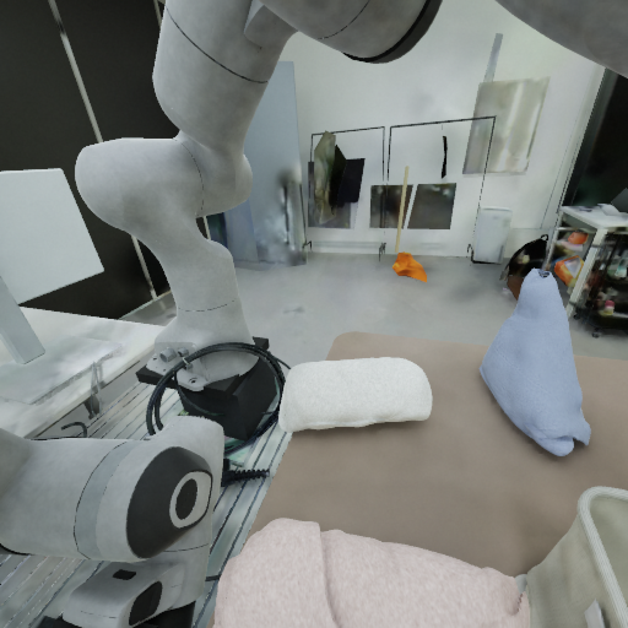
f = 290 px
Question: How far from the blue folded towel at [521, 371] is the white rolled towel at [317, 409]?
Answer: Approx. 30.7 centimetres.

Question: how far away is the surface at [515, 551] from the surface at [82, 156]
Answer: Approx. 63.7 centimetres.

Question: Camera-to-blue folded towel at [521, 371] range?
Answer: Approx. 43.1 centimetres.

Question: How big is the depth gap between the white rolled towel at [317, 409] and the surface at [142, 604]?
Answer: Approx. 14.9 centimetres.

